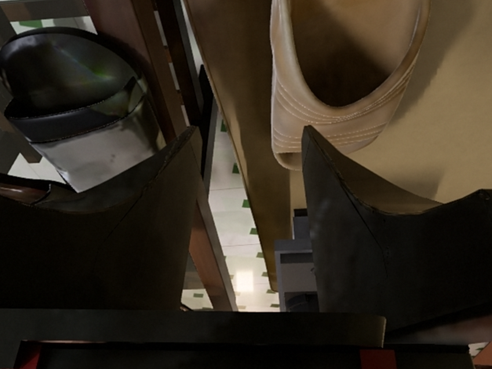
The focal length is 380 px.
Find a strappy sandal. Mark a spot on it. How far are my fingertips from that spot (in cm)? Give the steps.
Where the fingertips would meet: pixel (250, 121), depth ≈ 14.4 cm
Strappy sandal: pixel (42, 75), depth ≈ 21.6 cm
Ahead = object depth − fingertip depth = 21.6 − 14.4 = 7.2 cm
Right of the fingertips ≈ -12.0 cm
Down from the fingertips ≈ -3.4 cm
Total distance = √(ahead² + right² + down²) = √(7.2² + (-12.0)² + (-3.4)²) = 14.4 cm
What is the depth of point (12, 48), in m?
0.204
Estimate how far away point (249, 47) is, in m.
0.320
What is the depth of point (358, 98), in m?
0.327
